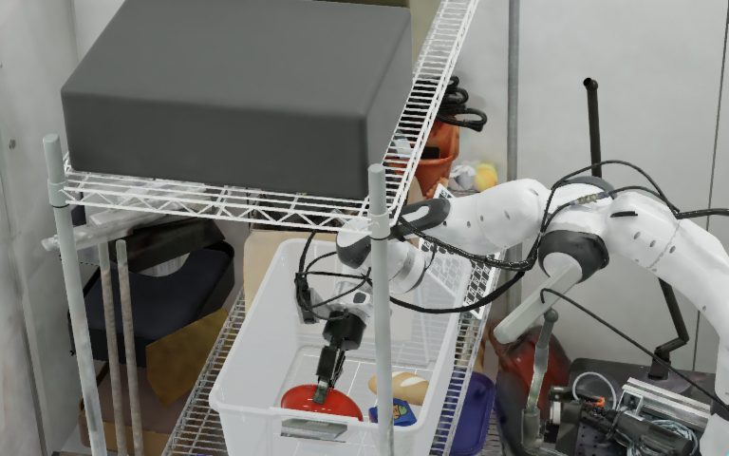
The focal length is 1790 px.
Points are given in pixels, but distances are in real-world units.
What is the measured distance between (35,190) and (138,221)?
36.6 cm

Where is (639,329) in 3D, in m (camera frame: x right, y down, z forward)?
(0.672, 0.247, 4.366)

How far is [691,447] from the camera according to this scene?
3283 millimetres

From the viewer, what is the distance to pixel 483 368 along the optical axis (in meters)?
4.556

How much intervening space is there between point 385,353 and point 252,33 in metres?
0.538

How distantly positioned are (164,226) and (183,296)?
364 mm

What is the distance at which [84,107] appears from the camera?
8.743 ft

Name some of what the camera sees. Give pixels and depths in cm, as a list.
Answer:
- crumpled grey ball (461, 180): 416.4 cm

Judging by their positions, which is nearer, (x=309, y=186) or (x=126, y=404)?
(x=309, y=186)

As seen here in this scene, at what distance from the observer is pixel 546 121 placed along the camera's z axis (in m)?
4.109

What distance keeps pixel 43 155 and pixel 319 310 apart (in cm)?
112.4

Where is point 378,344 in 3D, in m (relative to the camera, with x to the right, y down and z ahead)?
(0.021, 0.179, 2.746)

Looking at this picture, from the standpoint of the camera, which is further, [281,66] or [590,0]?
[590,0]

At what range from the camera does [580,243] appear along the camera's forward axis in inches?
118.49

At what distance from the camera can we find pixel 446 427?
13.263ft

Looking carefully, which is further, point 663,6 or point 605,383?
point 663,6

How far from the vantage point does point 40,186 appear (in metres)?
4.215

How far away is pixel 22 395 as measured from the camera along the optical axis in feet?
14.085
